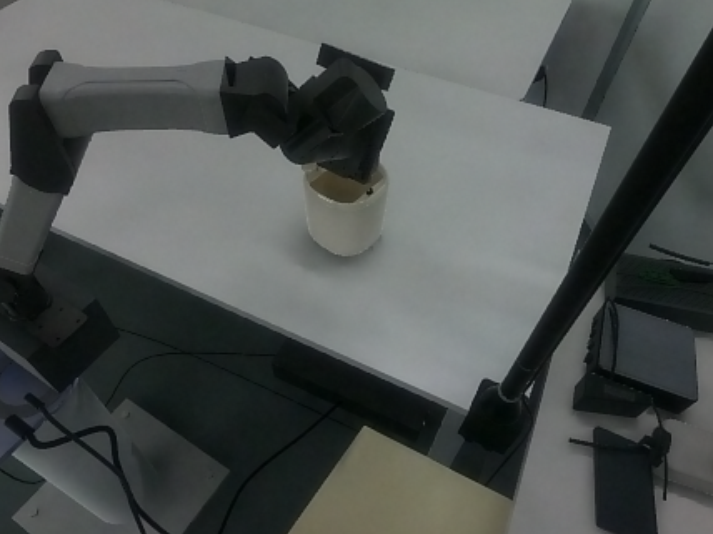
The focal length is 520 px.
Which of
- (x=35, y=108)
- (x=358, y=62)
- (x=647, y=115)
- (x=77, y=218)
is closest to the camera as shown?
(x=35, y=108)

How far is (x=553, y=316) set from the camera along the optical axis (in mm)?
558

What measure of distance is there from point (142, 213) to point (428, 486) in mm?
707

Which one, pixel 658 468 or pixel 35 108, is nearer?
pixel 35 108

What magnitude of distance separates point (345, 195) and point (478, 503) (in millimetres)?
577

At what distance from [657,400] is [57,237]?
6.479 feet

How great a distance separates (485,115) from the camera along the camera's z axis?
1220 mm

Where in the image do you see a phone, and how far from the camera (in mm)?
(632,493), 722 mm

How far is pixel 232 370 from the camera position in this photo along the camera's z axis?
1.622 meters

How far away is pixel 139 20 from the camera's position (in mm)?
1435

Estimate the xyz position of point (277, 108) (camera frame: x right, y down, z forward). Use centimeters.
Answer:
(-8.2, -16.1, 54.1)

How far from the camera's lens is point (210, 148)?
1114 millimetres

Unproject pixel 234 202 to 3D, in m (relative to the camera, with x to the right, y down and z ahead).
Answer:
(-0.240, -0.125, 1.017)

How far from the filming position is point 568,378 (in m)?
0.845

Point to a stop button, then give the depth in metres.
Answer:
(667,445), 0.732 metres

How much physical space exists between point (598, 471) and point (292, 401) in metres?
0.994

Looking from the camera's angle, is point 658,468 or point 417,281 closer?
point 658,468

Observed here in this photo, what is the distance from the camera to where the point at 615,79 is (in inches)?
69.07

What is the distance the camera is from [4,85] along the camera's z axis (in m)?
1.230
